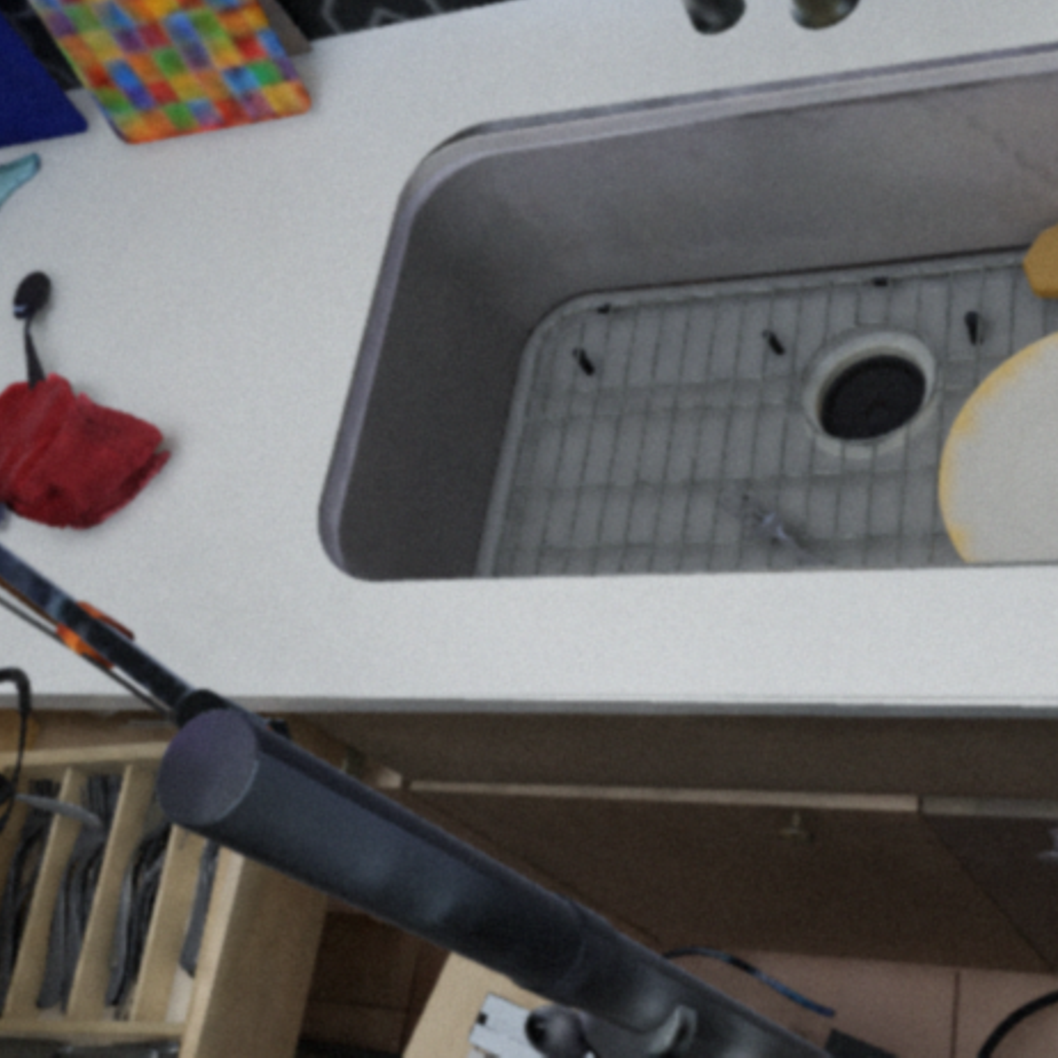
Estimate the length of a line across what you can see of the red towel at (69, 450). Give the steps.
Real size ≈ 11.0 cm
Edge pixels: (34, 522), (93, 403)
Size in pixels = √((93 − 34)² + (522 − 403)²) = 133 px
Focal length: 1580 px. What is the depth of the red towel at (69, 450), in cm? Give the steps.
Depth = focal length × real size ÷ size in pixels = 1580 × 11.0 ÷ 133 = 130.7 cm
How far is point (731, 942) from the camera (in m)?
1.811
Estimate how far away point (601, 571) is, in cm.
139.6
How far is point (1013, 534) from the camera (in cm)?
120.9
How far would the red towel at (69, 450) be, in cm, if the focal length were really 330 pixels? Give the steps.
Depth = focal length × real size ÷ size in pixels = 330 × 11.0 ÷ 133 = 27.3 cm
